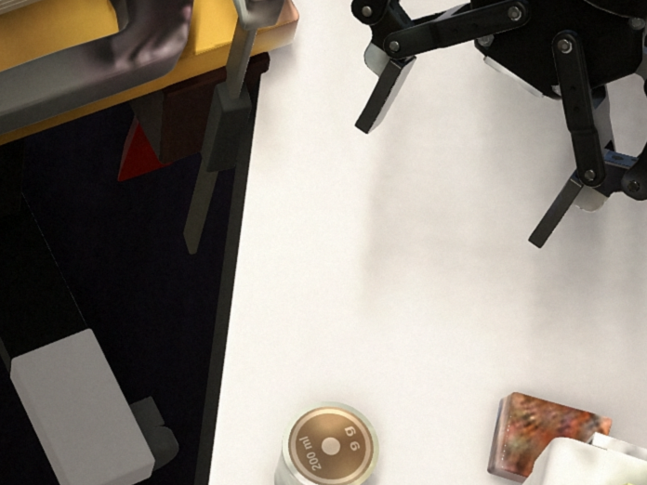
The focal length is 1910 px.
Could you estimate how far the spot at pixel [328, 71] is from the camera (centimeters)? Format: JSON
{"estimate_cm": 99.3}

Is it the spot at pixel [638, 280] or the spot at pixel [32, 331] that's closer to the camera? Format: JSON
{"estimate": "spot at pixel [638, 280]"}

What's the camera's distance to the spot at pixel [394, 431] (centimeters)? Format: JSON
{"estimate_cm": 91.1}

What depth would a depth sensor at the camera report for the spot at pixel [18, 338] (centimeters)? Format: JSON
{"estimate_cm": 159.2}

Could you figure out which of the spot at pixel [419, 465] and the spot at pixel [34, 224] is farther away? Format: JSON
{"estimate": "spot at pixel [34, 224]"}

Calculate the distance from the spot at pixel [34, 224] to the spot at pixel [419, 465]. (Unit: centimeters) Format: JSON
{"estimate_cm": 79.9}

